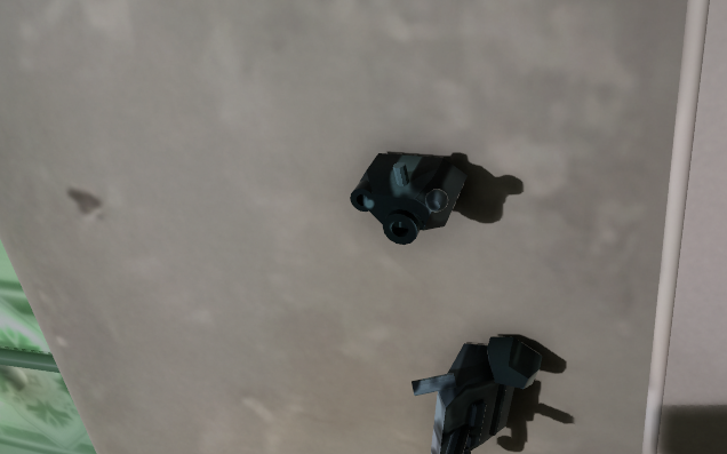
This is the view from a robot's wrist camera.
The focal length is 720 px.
Query: Can you tell how far pixel 286,287 is from the camera?
Result: 152 millimeters
Query: What's the as-the-crow-flies distance from the dark angular block at 469,417 to the dark back block at 391,194?
Result: 50 millimeters
Query: Give me the range from the camera to the dark angular block at 469,417.
Result: 137 millimeters
Query: Estimate the camera's range to pixel 447,439.
Result: 136 millimeters
Query: Which of pixel 545,323 and pixel 588,78 is at the greater distance from the camera?
Result: pixel 545,323
Query: Checking: how far is the dark back block at 391,194 from my camera right now?
Result: 115 millimeters
Query: Could you tell me how far apart pixel 117,85 and pixel 588,78 really are?
Result: 86 millimeters
Query: How far are pixel 286,287 and pixel 545,323 from each other?
Result: 54 millimeters
